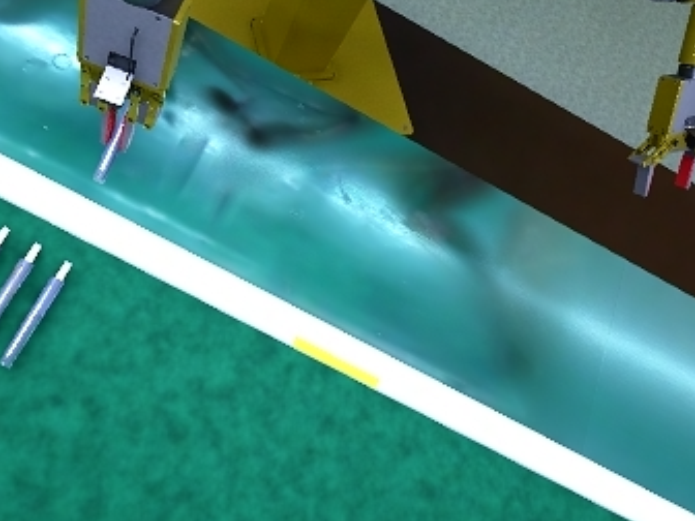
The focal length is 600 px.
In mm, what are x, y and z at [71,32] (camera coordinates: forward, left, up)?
(760, 372, 308)

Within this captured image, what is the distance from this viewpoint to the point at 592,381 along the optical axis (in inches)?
35.75

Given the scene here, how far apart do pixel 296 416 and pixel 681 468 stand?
0.561 m

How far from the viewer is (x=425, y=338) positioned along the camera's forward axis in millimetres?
834

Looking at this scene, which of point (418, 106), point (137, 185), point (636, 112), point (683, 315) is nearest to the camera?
point (137, 185)

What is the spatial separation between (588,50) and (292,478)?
193.4cm

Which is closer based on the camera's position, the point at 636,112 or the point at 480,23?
the point at 480,23

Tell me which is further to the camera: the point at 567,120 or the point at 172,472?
the point at 567,120

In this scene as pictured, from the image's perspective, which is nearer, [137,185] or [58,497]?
[58,497]

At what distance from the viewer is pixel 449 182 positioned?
90.9 cm

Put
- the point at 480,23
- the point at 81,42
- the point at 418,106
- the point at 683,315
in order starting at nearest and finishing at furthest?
the point at 81,42, the point at 683,315, the point at 418,106, the point at 480,23

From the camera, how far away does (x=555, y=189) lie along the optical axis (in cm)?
193.1

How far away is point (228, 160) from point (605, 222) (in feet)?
4.940

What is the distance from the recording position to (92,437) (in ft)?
2.183

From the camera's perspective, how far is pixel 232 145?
0.803 metres

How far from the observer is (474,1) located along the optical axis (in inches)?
79.64

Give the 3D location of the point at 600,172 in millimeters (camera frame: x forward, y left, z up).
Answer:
(2011, -798, 287)

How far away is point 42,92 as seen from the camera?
28.68 inches

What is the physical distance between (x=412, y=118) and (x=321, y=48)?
1.899 ft

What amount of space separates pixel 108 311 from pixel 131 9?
35.7cm

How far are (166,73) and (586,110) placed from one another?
1.809 m

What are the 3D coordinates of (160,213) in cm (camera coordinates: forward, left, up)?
(74.6, 23.9, 6.0)

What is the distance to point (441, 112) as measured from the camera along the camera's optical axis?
1.857 meters
